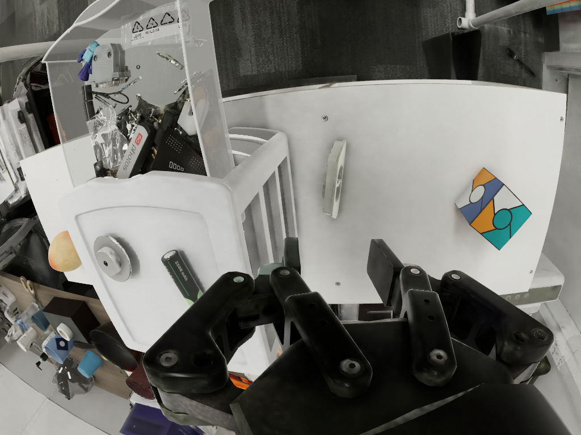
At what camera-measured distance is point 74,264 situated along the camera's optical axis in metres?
0.446

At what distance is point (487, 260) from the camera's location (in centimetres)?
35.1

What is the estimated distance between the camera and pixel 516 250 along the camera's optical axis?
0.335 meters

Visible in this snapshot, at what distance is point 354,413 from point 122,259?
0.702ft

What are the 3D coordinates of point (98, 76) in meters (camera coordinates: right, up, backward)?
(-0.166, 0.122, -0.203)

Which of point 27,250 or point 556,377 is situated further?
point 27,250

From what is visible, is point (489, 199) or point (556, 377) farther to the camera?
point (556, 377)

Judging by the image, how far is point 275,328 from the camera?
12.0 centimetres

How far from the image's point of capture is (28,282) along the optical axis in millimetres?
768

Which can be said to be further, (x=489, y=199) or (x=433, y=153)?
(x=433, y=153)

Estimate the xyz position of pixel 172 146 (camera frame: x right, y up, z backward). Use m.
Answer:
(-0.092, 0.056, -0.220)

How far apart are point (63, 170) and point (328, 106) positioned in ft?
1.483

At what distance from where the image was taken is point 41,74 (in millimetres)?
972

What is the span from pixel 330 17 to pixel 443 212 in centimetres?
89.2

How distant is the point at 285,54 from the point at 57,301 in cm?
114.9

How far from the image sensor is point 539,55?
0.756 metres

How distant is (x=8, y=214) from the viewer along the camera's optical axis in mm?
1154
